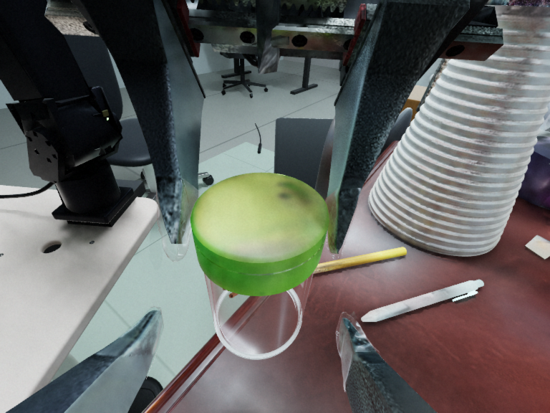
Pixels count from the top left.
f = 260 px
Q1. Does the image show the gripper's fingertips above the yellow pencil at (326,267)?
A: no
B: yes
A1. A

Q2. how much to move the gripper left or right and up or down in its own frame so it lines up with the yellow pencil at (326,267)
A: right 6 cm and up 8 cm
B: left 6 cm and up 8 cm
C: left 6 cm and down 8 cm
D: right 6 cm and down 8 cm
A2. D

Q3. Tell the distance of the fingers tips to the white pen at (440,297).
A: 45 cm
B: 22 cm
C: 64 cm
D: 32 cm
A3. B

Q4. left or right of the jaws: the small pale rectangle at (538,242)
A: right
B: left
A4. A

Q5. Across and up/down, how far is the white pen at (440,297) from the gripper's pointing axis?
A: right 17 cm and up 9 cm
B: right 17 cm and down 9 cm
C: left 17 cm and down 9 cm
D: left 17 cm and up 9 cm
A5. B

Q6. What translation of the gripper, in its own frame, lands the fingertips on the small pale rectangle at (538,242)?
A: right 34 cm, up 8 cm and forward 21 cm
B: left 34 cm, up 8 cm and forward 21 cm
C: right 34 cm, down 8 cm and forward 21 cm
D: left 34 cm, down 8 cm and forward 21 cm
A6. C

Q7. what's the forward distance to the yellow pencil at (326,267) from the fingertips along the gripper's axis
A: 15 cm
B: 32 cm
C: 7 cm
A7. A

